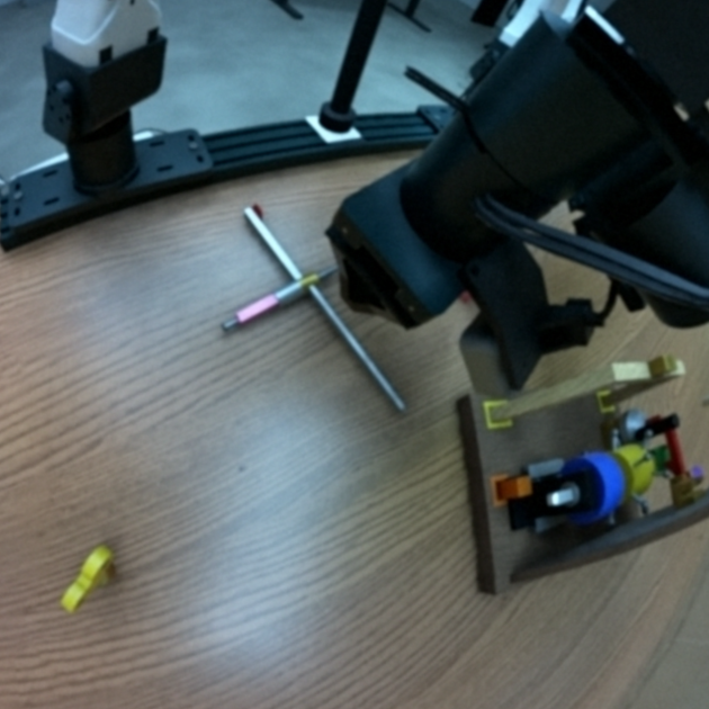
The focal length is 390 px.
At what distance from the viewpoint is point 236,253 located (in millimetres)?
322

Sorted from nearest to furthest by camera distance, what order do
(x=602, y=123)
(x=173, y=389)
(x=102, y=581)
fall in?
(x=602, y=123), (x=102, y=581), (x=173, y=389)

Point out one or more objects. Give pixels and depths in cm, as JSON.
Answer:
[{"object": "rod", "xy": [293, 287], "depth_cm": 31.1}, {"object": "arch", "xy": [540, 401], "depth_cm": 26.9}, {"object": "hammer", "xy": [671, 422], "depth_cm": 26.2}, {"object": "yellow cylinder", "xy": [643, 474], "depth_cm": 24.1}, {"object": "black upright block", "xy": [571, 492], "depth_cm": 23.6}, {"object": "key", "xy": [102, 567], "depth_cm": 17.0}]

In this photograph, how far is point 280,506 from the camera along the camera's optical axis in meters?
0.258

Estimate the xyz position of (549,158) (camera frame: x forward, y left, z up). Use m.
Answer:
(0.105, -0.064, 0.062)

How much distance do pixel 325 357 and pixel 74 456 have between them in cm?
20.8

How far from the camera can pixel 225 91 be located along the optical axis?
4.843 ft

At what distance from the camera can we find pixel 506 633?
0.868ft

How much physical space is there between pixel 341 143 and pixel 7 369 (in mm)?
396

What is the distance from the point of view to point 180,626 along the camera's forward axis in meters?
0.203

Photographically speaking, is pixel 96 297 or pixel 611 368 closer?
pixel 611 368

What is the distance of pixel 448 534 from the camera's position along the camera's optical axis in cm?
28.6

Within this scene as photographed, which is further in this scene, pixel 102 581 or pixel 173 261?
pixel 173 261

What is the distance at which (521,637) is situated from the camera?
0.872 ft

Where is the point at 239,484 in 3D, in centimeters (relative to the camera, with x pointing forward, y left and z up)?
(25.5, 7.9, -9.1)

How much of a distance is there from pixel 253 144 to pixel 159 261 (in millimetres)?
168

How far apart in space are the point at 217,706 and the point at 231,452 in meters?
0.194

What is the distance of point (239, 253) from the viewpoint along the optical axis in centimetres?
32.3
